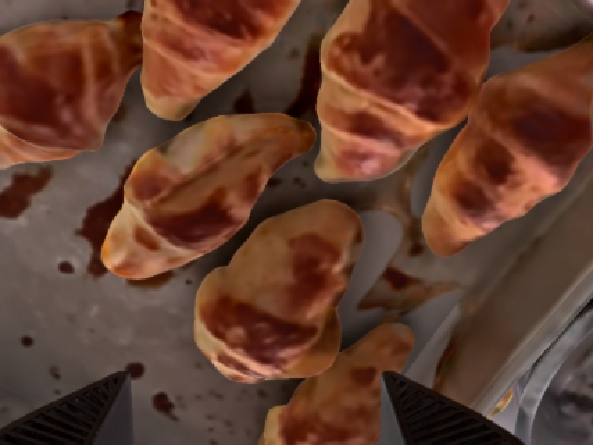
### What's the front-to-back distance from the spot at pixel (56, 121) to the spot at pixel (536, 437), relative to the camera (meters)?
0.212 m

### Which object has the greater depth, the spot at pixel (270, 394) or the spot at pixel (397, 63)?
the spot at pixel (270, 394)

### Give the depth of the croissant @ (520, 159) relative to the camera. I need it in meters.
0.255 m

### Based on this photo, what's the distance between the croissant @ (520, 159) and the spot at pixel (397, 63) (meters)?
0.057 m

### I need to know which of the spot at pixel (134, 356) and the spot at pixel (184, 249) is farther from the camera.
the spot at pixel (134, 356)

